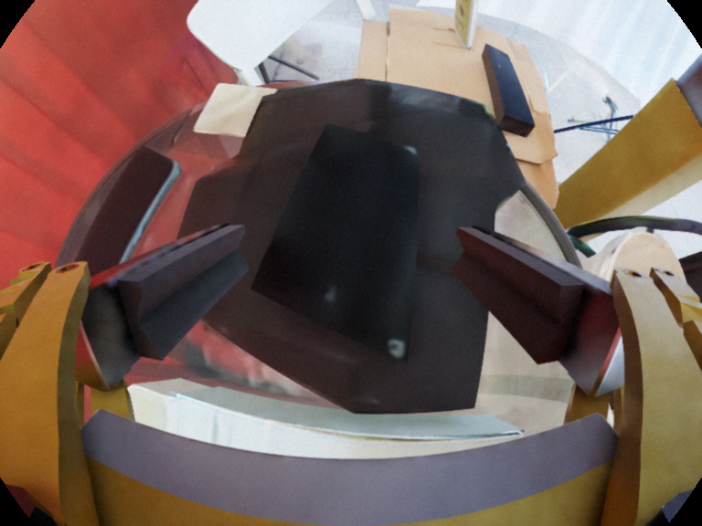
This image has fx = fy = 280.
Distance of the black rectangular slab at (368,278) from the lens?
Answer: Roughly 13.1 cm.
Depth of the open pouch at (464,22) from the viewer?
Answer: Roughly 35.9 cm.
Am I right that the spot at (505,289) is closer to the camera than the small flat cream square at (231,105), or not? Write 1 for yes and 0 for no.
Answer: 1
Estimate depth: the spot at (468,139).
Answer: Roughly 17.8 cm.
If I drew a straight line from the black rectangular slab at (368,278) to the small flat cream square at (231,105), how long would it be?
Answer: Roughly 21.6 cm.
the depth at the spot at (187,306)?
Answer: Roughly 7.0 cm.
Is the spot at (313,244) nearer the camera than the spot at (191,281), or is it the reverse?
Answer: The spot at (191,281).
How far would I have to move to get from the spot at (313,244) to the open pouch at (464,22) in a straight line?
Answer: Roughly 54.0 cm.
